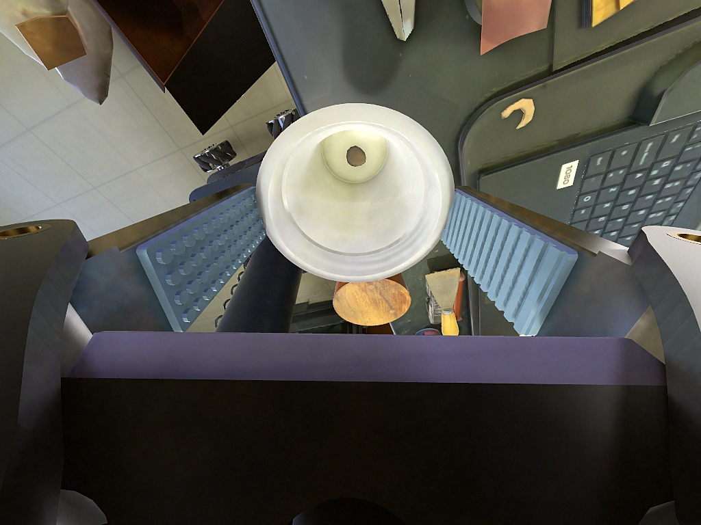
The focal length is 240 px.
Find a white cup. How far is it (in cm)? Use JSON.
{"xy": [341, 236], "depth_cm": 13.3}
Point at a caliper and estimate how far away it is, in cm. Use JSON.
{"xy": [393, 18], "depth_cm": 17.9}
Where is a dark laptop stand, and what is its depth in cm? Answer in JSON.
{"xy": [619, 81], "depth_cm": 19.3}
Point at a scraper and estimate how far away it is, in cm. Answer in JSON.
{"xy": [437, 281], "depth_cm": 34.5}
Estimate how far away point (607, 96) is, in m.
0.20
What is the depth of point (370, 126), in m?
0.09
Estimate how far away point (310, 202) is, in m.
0.13
